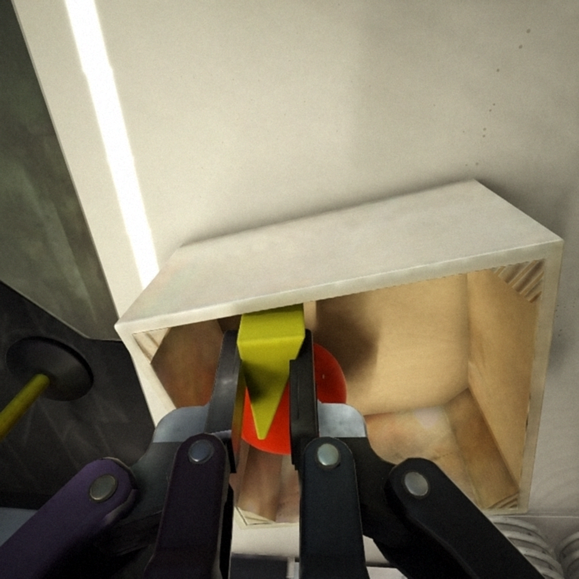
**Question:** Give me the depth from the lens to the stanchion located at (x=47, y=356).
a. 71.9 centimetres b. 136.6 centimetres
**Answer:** b

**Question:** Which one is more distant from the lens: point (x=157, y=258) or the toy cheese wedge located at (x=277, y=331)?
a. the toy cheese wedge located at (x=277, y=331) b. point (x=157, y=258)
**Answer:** b

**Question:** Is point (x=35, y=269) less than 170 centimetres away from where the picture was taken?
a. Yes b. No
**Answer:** a

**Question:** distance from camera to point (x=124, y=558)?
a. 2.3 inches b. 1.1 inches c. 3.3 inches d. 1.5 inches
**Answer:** c

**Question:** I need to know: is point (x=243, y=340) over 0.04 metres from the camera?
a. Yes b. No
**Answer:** a

